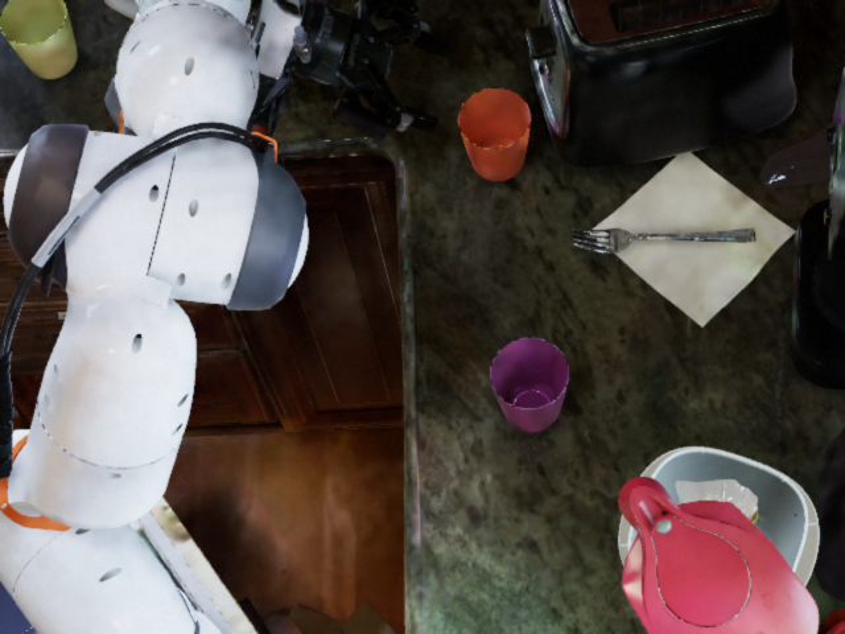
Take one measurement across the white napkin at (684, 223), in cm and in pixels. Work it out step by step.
True size ≈ 15.6 cm
Edge pixels: (643, 186), (748, 282)
Size in the image = √((748 - 643)² + (282 - 186)²) = 142 px
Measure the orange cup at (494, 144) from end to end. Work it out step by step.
True size ≈ 10.0 cm
Edge pixels: (494, 87), (494, 180)
Size in the image = 180 - 87 = 93 px
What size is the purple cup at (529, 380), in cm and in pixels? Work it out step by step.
True size ≈ 9.5 cm
Edge pixels: (529, 338), (529, 431)
Size in the image = 431 - 338 = 93 px
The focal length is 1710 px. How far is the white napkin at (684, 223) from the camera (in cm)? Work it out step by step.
Distance from the camera = focal length × true size / size in the image = 1710 × 15.6 / 142 = 187.9 cm
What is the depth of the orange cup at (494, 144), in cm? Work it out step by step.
Distance from the camera = focal length × true size / size in the image = 1710 × 10.0 / 93 = 183.9 cm
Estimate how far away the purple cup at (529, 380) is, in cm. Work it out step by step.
Distance from the camera = focal length × true size / size in the image = 1710 × 9.5 / 93 = 174.7 cm
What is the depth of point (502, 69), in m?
1.91
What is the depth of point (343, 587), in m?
2.61
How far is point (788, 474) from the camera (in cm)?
166.4
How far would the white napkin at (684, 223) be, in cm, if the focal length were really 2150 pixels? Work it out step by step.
Distance from the camera = focal length × true size / size in the image = 2150 × 15.6 / 142 = 236.2 cm
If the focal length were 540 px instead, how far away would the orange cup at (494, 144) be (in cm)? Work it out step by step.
Distance from the camera = focal length × true size / size in the image = 540 × 10.0 / 93 = 58.1 cm
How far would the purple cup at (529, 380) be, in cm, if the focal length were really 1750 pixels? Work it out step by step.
Distance from the camera = focal length × true size / size in the image = 1750 × 9.5 / 93 = 178.8 cm
